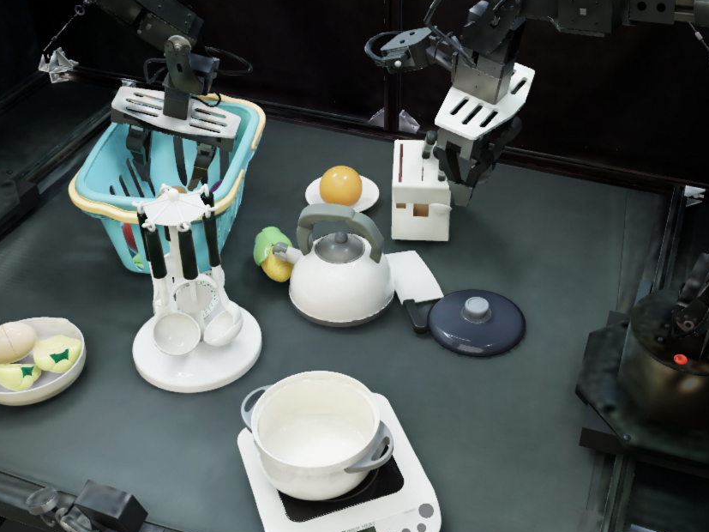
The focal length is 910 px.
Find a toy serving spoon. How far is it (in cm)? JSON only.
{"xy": [232, 322], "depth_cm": 100.7}
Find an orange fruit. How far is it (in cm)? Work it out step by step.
Pixel: (342, 184)
Endpoints: (319, 183), (362, 190)
Apparent span = √((362 - 319)² + (190 - 183)²) = 44 px
Actual span ≈ 5.8 cm
Distance from the camera = focal length × actual span / apparent span = 910 × 5.8 / 44 = 120.0 cm
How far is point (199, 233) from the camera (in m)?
1.064
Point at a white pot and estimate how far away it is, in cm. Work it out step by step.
Pixel: (333, 422)
Endpoints: (258, 458), (379, 409)
Apparent span = √((379 - 258)² + (458 - 409)²) = 131 px
Actual span ≈ 11.6 cm
Distance from the camera = focal length × actual span / apparent span = 910 × 11.6 / 131 = 80.6 cm
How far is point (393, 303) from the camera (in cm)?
109.5
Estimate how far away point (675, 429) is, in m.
0.889
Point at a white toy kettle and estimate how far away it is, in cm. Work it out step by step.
Pixel: (360, 293)
Endpoints: (311, 204), (358, 325)
Apparent span = √((358 - 311)² + (325 - 204)²) = 130 px
Actual span ≈ 15.0 cm
Distance from the camera = focal length × actual span / apparent span = 910 × 15.0 / 130 = 105.0 cm
